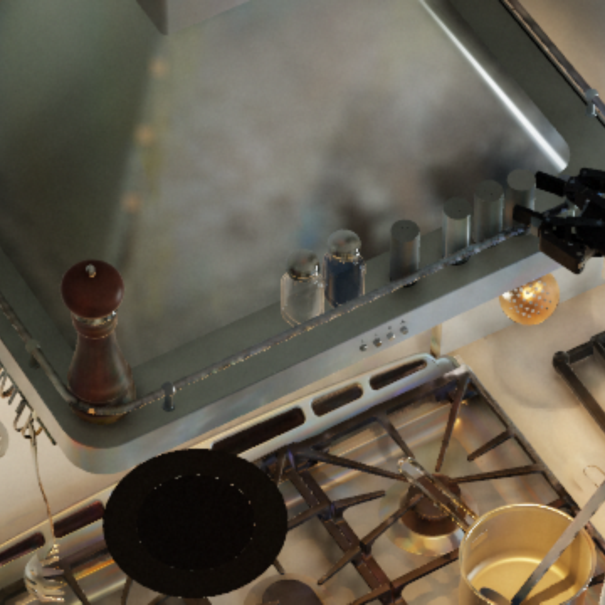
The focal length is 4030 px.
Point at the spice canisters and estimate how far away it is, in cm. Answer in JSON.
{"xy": [456, 209], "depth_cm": 445.7}
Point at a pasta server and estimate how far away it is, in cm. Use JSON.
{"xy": [32, 589], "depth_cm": 475.6}
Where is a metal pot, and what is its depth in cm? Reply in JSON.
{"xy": [499, 543], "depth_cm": 515.7}
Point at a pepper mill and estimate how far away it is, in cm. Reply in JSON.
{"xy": [99, 380], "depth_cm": 430.7}
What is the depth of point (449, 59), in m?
4.483
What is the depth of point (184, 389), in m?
4.387
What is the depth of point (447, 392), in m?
5.374
